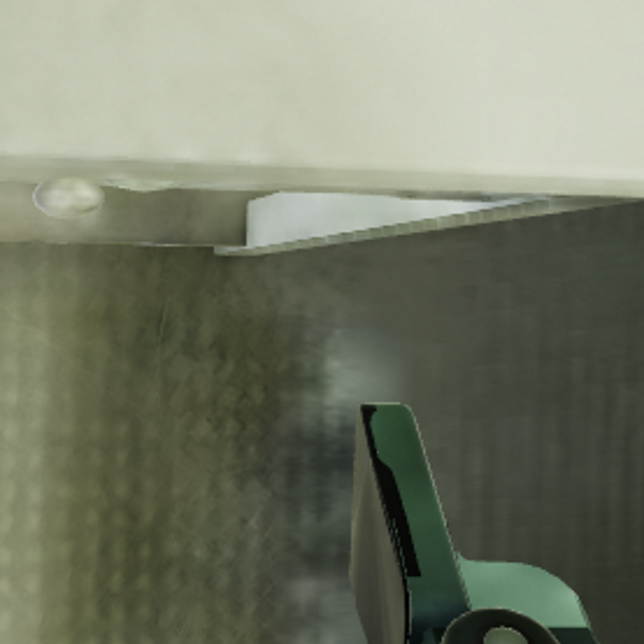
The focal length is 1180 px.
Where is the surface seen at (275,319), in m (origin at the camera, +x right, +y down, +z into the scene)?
(-0.033, -0.002, 0.829)

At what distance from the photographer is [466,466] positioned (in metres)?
0.877

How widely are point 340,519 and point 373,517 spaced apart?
712 millimetres

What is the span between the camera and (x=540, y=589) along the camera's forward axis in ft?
0.436

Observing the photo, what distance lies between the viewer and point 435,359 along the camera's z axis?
86.8 cm

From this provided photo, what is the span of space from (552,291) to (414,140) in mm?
786

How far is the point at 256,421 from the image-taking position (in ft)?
2.712

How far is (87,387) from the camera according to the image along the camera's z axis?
2.586ft

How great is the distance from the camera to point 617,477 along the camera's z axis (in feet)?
3.004

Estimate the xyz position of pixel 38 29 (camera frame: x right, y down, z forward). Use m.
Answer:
(-0.028, -0.029, 0.113)

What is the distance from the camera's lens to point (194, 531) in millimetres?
814

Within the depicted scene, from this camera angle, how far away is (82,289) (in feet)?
2.577

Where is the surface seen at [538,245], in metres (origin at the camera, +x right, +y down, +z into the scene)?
(0.156, -0.057, 0.891)

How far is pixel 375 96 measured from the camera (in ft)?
0.408

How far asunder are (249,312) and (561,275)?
0.781 feet
